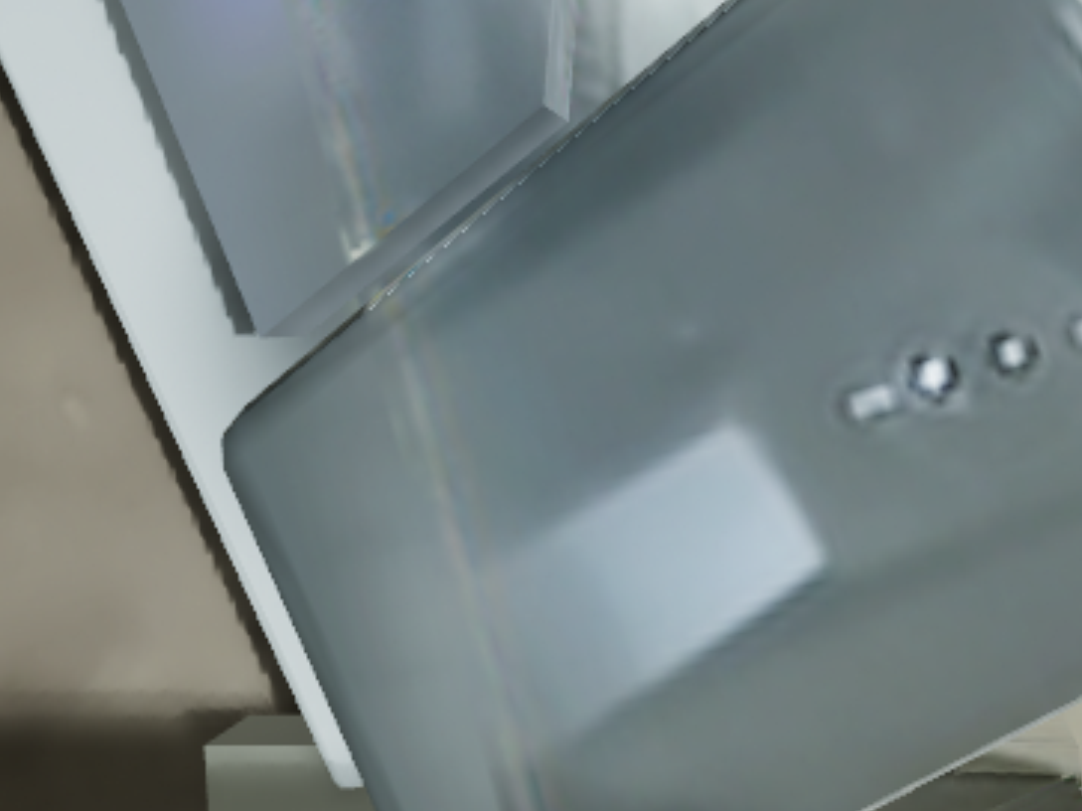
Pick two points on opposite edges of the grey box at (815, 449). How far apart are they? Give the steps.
Actual size ≈ 13.3 cm
Opposite edges: (627, 83), (973, 756)
Apparent size = √((973 − 627)² + (756 − 83)²) = 757 px
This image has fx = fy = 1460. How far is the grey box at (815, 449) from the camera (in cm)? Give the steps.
Distance from the camera = focal length × actual size ÷ apparent size = 1460 × 13.3 ÷ 757 = 25.7 cm
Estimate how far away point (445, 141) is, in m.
0.326
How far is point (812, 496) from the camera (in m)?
0.259
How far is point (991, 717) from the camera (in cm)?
25.1
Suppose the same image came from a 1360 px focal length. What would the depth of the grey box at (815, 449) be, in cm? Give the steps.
Distance from the camera = focal length × actual size ÷ apparent size = 1360 × 13.3 ÷ 757 = 23.9 cm
